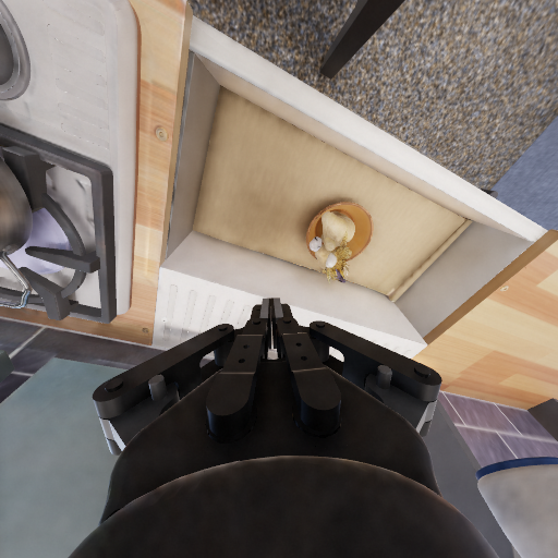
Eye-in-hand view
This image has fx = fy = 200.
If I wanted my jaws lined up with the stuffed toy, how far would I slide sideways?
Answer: 6.7 cm to the right, roughly.
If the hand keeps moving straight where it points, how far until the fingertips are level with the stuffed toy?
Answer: 8.7 cm forward.
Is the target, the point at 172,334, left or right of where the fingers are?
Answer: It's left for the point at 172,334.
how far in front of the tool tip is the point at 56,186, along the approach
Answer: Around 0.6 cm forward.
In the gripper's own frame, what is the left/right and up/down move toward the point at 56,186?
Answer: You'd move 13.7 cm to the left and 8.9 cm up.
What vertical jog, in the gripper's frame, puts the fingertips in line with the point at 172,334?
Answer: The TCP, moving up or down in the end effector's frame to center on the point at 172,334, needs to go 5.4 cm down.
